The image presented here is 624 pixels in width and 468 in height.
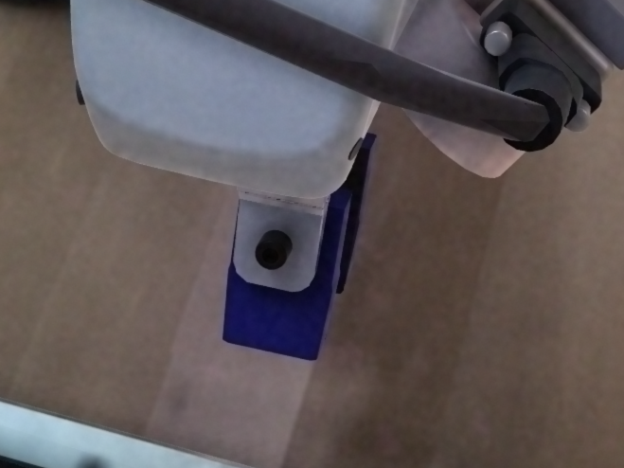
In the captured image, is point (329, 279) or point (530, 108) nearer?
point (530, 108)

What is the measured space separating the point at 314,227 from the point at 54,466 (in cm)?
7.7

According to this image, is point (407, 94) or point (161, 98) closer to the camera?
point (407, 94)

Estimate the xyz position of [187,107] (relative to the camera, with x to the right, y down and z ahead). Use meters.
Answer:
(-0.016, -0.016, 0.173)

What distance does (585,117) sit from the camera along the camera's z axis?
0.598ft

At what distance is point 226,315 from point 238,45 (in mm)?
110

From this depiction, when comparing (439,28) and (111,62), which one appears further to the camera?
(439,28)

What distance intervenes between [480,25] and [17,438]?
0.462 feet

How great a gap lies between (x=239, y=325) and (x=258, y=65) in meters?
0.110

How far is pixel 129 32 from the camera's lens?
171mm

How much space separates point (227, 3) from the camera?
0.131m

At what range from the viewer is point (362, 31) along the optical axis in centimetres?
16.6

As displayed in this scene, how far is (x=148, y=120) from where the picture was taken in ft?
0.574

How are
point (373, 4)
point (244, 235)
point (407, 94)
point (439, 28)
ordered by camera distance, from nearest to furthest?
point (407, 94), point (373, 4), point (439, 28), point (244, 235)

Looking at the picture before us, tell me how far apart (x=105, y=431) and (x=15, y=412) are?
0.064ft

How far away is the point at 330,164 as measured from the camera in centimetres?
17.6

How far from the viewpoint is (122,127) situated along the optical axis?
177 mm

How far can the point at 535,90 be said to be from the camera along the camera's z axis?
164 mm

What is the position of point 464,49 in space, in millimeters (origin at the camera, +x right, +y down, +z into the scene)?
(22, -26, 194)

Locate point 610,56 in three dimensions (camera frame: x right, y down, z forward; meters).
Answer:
(0.044, -0.026, 0.200)

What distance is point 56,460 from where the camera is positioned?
0.927 feet

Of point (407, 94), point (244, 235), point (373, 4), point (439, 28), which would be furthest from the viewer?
point (244, 235)

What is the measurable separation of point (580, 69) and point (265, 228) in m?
0.085
